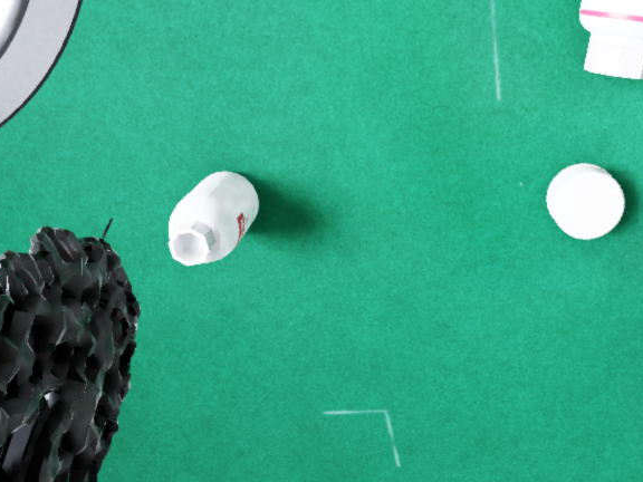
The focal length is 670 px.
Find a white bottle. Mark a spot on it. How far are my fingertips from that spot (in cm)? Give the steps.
Where the fingertips would meet: pixel (411, 281), depth: about 8.2 cm
White bottle: pixel (198, 237), depth: about 24.7 cm
Forward = object depth - fingertip depth = 24.7 - 8.2 = 16.5 cm
Right of the fingertips: about -7.4 cm
Down from the fingertips: about -0.6 cm
Straight-line distance = sqrt(forward^2 + right^2 + down^2) = sqrt(16.5^2 + (-7.4)^2 + (-0.6)^2) = 18.1 cm
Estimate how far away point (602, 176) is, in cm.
27.2
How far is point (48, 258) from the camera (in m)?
0.065
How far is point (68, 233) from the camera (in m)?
0.070
